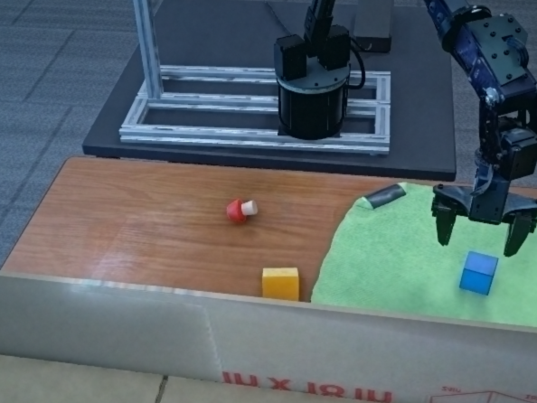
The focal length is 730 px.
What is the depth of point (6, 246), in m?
1.874
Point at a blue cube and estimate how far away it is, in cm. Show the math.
Pixel: (476, 269)
Edges: (473, 291), (483, 254)
Span in pixels = sqrt((483 - 473)**2 + (291 - 254)**2) = 38 px
True span ~ 4.0 cm
Distance = focal length * true span / span in pixels = 730 * 4.0 / 38 = 76.8 cm
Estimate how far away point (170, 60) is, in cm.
122.5
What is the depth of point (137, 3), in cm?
100.6
